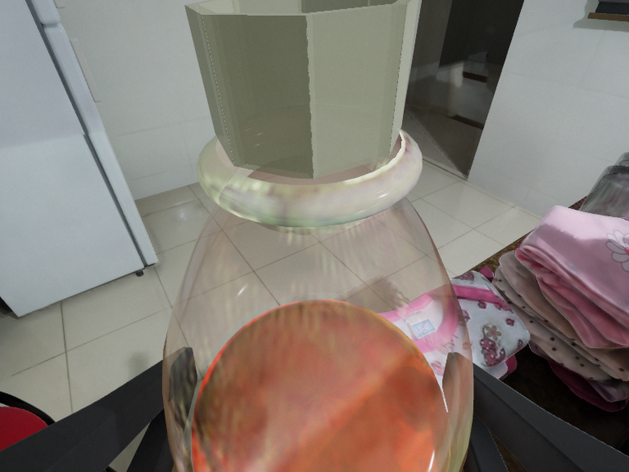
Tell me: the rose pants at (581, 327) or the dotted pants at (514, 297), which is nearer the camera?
rose pants
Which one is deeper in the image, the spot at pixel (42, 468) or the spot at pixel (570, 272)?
spot at pixel (570, 272)
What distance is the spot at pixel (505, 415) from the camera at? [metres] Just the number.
0.072
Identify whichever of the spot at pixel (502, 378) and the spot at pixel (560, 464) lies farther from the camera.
spot at pixel (502, 378)
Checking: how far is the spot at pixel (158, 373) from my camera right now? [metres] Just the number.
0.085
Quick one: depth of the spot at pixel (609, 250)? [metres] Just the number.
0.352
